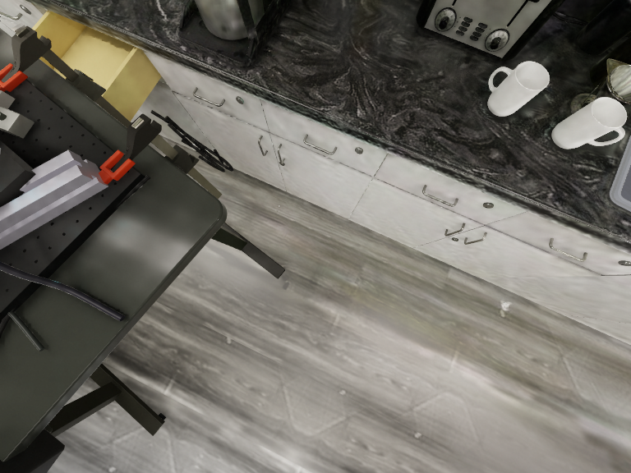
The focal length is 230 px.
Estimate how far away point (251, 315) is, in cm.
133.0
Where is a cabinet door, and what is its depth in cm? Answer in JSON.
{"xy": [402, 215], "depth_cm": 96.4}
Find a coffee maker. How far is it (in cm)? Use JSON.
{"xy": [192, 19], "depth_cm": 61.6}
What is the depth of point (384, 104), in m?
0.598
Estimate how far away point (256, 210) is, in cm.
144.6
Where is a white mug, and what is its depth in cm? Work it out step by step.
Pixel: (533, 82)
Edges: (500, 67), (527, 101)
Apparent span = sqrt((527 - 500)^2 + (101 - 67)^2) = 43 px
Physical span ≈ 10.3 cm
Distance = focal length * physical span / apparent span = 230 * 10.3 / 43 = 55.1 cm
